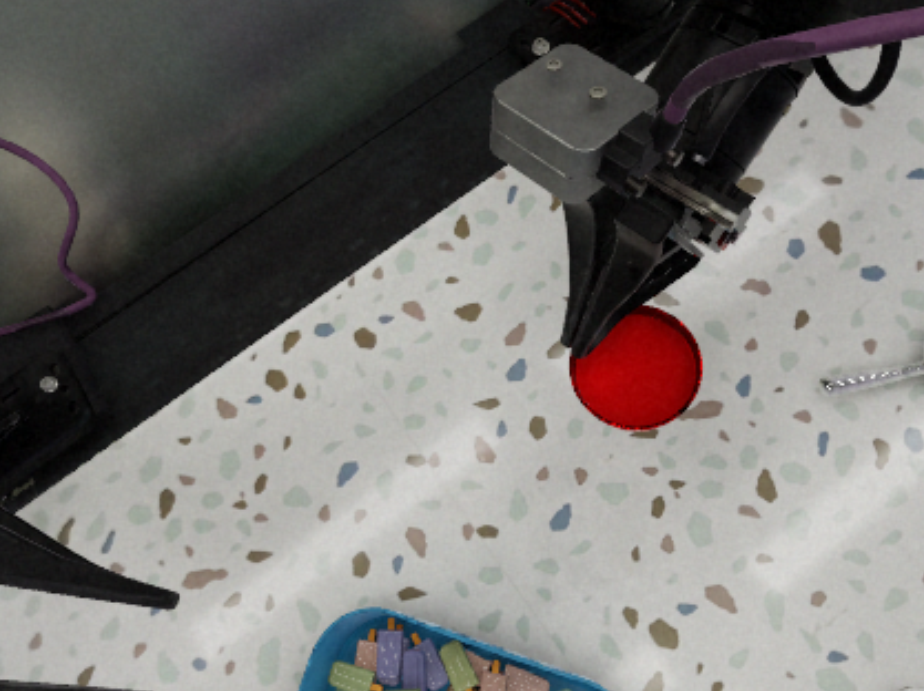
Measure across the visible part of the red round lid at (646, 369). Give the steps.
Real size ~ 6.4 cm
Opposite edges: (587, 409), (693, 338)
Apparent size = sqrt((693 - 587)**2 + (409 - 338)**2) = 128 px
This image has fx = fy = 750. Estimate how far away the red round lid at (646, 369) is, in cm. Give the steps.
Distance from the camera = focal length * real size / apparent size = 750 * 6.4 / 128 = 37.5 cm
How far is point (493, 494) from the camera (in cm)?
48.9
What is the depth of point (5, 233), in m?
0.61
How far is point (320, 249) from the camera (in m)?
0.57
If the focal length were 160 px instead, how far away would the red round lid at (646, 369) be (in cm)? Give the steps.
Distance from the camera = focal length * real size / apparent size = 160 * 6.4 / 128 = 8.0 cm
